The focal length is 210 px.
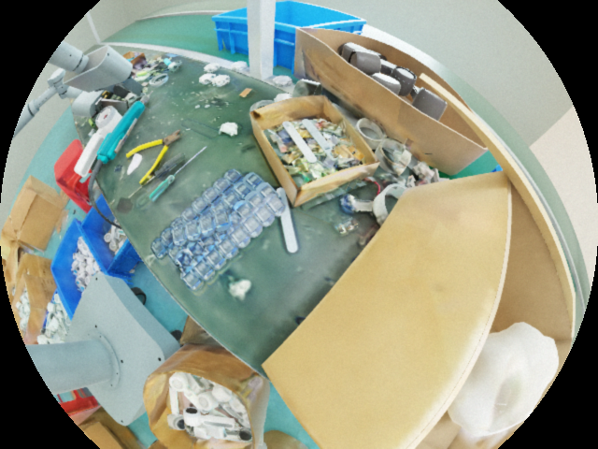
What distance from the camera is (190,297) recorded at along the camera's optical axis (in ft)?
0.752

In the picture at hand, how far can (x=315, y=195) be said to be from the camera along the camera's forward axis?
0.279 m

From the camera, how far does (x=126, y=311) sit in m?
0.521

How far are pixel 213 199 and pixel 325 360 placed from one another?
24.2 cm

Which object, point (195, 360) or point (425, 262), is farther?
point (195, 360)

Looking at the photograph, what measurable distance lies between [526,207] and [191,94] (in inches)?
23.92

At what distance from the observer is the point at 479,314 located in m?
0.079

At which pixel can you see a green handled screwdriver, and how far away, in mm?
(159, 190), 263 mm

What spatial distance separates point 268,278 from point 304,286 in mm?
46

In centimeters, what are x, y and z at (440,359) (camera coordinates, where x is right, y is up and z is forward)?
(7.9, -7.5, 7.8)

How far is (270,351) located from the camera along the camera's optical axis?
218 millimetres

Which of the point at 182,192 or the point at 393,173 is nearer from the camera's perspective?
the point at 182,192

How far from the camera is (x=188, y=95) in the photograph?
0.360 metres

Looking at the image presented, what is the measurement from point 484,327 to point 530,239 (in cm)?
17.0

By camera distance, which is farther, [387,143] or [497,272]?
[387,143]

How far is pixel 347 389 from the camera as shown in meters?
0.098

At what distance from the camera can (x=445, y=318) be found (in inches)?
3.75

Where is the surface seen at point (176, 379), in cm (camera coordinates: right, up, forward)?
(-36.4, -45.8, 41.2)

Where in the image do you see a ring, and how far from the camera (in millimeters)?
(390,168), 318 millimeters
